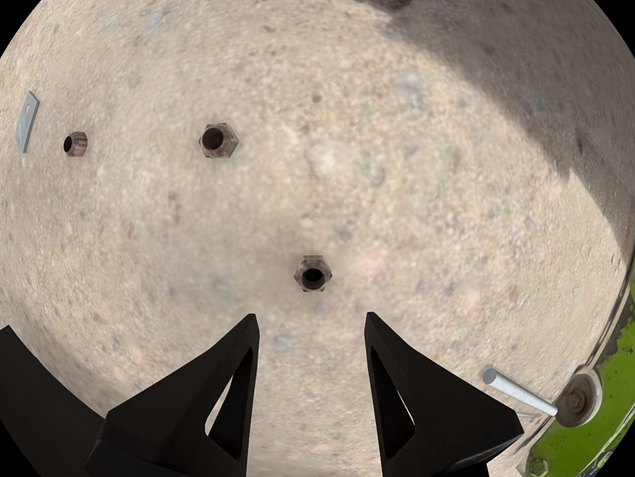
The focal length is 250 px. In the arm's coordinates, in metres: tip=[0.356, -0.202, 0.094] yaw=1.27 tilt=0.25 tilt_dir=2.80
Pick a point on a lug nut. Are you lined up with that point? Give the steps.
Lug nut: at (307, 273)
Spot straight below the gripper: (311, 291)
Gap right in the image ≈ -0.003 m
Gap up in the image ≈ 0.009 m
Image right, in the arm's axes = (cos(yaw), sin(yaw)) = (cos(1.27), sin(1.27)) = (0.296, 0.955)
Image up, in the arm's axes = (-sin(yaw), cos(yaw)) = (-0.955, 0.296)
Move = gap right × image right + gap up × image up = -0.003 × (0.296, 0.955) + 0.009 × (-0.955, 0.296) = (-0.009, 0.000) m
New position = tip + move = (0.356, -0.202) + (-0.009, 0.000) = (0.347, -0.202) m
Length of the move = √((-0.009)² + 0.000²) = 0.009 m
Lined up (within 0.02 m)? 0.009 < 0.02, so yes
